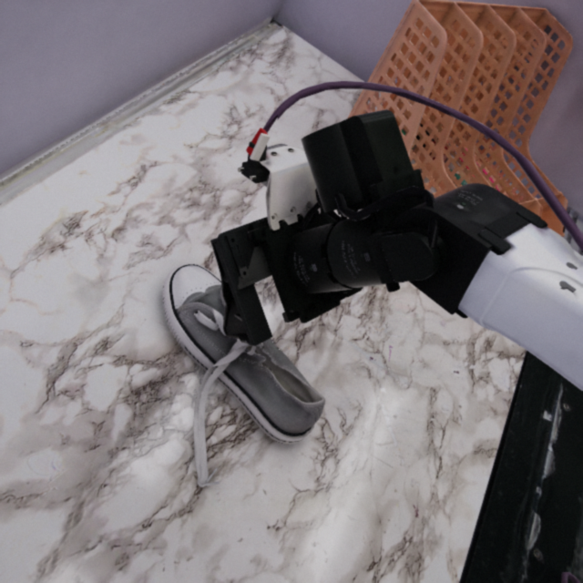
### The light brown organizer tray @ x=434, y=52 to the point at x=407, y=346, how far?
16.4 inches

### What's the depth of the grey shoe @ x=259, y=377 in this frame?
24.5 inches

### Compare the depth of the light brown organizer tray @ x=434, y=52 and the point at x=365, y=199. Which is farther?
the light brown organizer tray @ x=434, y=52

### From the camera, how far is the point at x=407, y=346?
30.7 inches

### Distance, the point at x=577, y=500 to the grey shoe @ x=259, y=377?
18.7 inches

